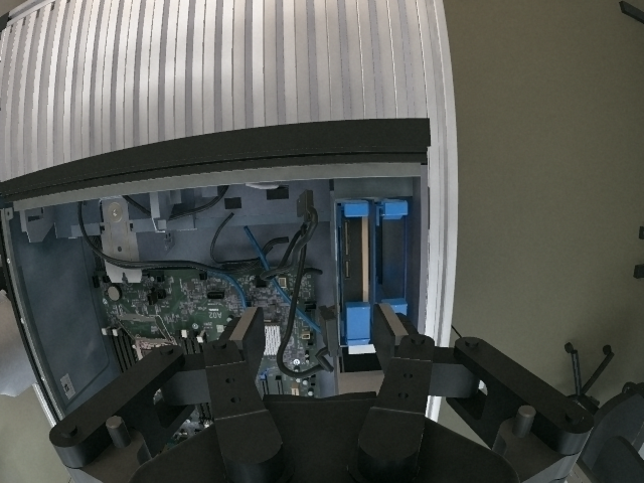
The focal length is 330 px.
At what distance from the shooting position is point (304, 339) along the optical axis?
1.358ft

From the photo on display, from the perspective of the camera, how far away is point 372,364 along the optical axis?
336 mm

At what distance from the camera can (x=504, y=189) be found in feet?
3.964

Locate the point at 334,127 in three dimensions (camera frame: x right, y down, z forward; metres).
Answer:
(0.009, -0.078, 0.220)

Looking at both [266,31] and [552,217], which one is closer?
[266,31]

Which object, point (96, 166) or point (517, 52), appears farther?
point (517, 52)

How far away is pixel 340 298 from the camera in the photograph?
27.8cm

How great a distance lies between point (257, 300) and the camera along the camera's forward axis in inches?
15.87

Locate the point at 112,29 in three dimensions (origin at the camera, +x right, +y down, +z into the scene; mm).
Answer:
(-306, -309, 350)

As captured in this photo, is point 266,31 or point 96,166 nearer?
point 96,166

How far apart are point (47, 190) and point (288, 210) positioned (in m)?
0.229

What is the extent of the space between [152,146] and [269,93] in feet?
0.657

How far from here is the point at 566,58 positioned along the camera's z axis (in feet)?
3.567

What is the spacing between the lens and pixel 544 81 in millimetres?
1114

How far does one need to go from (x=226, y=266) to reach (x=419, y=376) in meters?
0.356

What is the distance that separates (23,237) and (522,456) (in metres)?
0.436

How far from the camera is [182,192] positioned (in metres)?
0.293

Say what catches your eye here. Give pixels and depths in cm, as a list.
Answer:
- cable plug (301, 209): 20.0 cm
